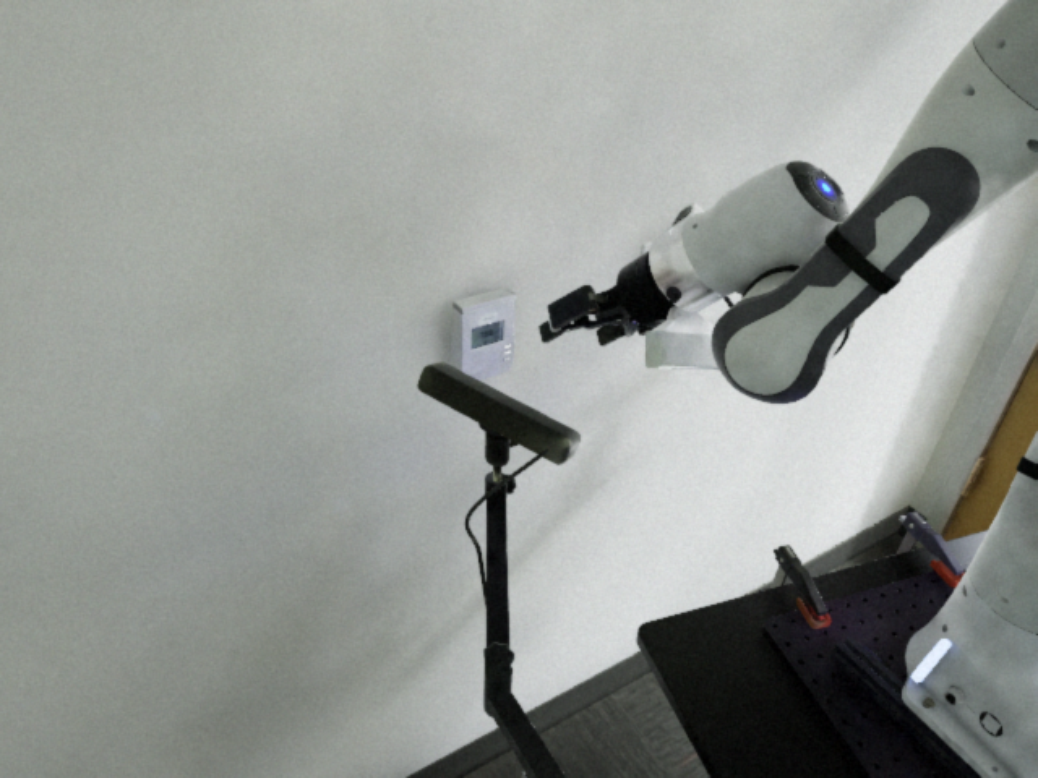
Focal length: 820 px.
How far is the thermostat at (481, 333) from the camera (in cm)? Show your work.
Physical size ≈ 8.6 cm
Edges: (450, 333), (515, 333)
Size in pixels = 515 − 450 = 65 px
Depth = focal length × physical size ÷ size in pixels = 820 × 8.6 ÷ 65 = 108.5 cm
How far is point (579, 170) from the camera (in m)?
1.015
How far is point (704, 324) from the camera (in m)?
0.847
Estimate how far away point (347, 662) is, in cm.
128.3
